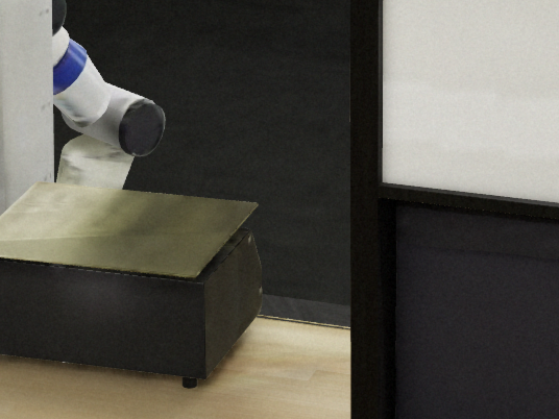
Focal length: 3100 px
Operator: How far would I have to move to get from point (450, 119) to point (406, 21) in a straight line?
[A] 0.4 ft
[B] 0.2 ft
Robot: A
Operator: distance camera point (483, 312)
[A] 12.9 ft
[B] 25.1 ft
Robot: A
Operator: Estimate, in the real 3D scene, the distance from point (58, 359) to point (500, 345).
[A] 4.7 ft
[B] 0.5 ft
[C] 2.2 ft
[D] 1.1 ft
Robot: C
Operator: Along the viewing direction, how far away is point (500, 345)?
[A] 49.4 ft
[B] 25.3 ft
[C] 12.9 ft
[D] 96.6 ft
Robot: C
